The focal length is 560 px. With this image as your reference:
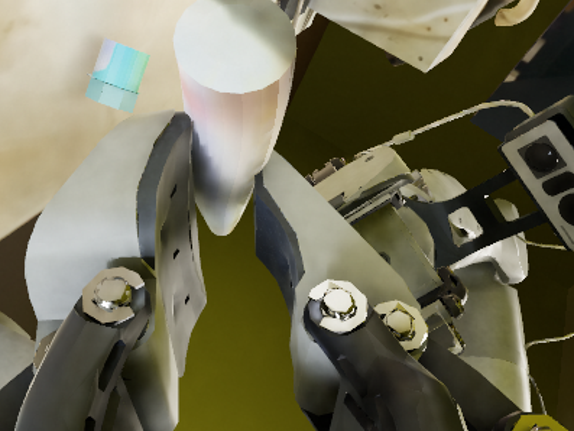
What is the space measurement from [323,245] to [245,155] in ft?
0.069

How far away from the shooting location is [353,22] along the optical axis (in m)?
0.559

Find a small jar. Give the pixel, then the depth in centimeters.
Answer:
[114, 57], 27.7 centimeters

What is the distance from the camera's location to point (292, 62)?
0.269 ft

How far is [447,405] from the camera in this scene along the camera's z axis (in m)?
0.069

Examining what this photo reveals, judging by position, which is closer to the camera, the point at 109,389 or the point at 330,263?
the point at 109,389

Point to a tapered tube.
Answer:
(233,62)

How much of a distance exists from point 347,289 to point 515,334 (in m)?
0.611

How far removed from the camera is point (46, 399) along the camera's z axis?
6.5cm

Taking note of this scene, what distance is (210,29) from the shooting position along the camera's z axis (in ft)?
0.262

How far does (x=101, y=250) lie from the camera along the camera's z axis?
0.265ft

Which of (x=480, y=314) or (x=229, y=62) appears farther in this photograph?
(x=480, y=314)

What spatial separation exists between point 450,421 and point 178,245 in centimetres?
6.1

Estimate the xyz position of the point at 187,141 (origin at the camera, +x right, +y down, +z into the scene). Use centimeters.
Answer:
(-1.7, -1.3, 9.3)

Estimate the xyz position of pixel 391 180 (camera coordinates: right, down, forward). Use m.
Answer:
(0.037, -0.013, 0.207)

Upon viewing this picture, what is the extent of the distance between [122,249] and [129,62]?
8.80 inches

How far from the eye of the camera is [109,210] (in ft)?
0.264

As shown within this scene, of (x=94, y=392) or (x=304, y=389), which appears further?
(x=304, y=389)

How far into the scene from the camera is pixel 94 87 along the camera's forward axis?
28.3 cm
